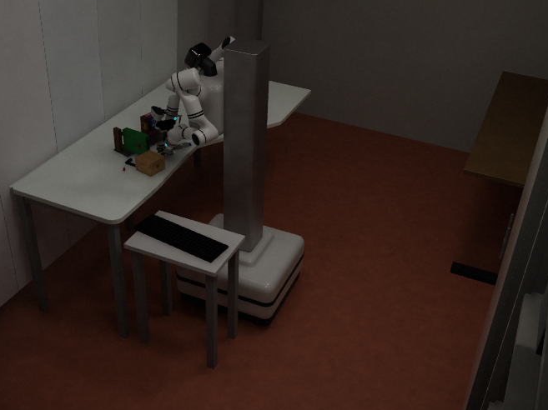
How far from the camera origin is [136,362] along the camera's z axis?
3303mm

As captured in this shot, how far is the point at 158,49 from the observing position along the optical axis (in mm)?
4031

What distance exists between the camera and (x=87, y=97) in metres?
3.529

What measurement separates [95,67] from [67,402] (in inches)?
65.13

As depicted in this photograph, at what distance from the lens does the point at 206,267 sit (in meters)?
2.941

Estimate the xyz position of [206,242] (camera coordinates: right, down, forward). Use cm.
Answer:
(-30.3, 17.0, 305.4)

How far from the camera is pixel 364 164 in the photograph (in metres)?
4.968

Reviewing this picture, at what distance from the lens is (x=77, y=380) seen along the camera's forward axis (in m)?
3.196

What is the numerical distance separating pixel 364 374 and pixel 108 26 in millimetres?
2186

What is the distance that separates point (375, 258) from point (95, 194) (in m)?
1.731

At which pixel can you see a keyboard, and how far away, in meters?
(209, 252), 2.992 meters

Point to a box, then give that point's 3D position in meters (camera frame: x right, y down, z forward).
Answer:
(154,161), at (-0.572, -0.210, 3.274)

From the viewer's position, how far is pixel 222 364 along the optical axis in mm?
3310

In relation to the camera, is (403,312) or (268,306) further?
(403,312)

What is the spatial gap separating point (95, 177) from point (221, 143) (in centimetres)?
195.2

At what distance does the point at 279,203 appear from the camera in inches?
176.88

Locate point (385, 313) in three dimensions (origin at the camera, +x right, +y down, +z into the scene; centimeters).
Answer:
(60.3, 58.8, 365.5)

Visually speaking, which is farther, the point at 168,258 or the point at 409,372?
the point at 409,372
